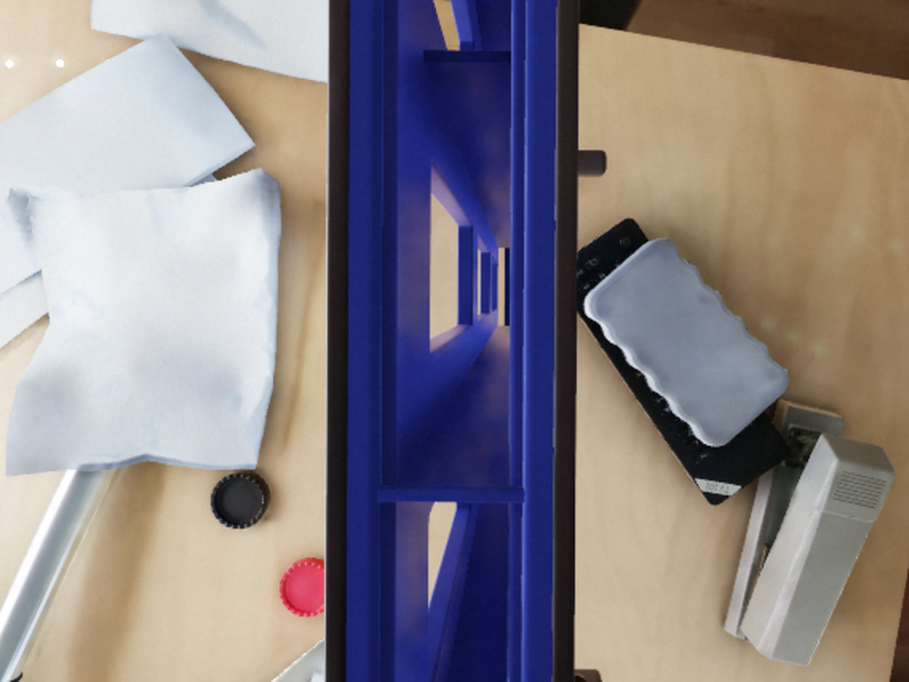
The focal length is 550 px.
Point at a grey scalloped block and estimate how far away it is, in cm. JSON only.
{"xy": [719, 376], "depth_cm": 28.1}
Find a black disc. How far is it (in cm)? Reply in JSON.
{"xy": [230, 494], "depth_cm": 31.6}
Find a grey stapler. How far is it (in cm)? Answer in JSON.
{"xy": [820, 535], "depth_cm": 27.7}
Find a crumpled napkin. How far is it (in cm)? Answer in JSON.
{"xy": [130, 302], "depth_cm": 30.1}
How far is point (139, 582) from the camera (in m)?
0.320
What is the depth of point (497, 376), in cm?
8.9
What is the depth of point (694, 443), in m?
0.300
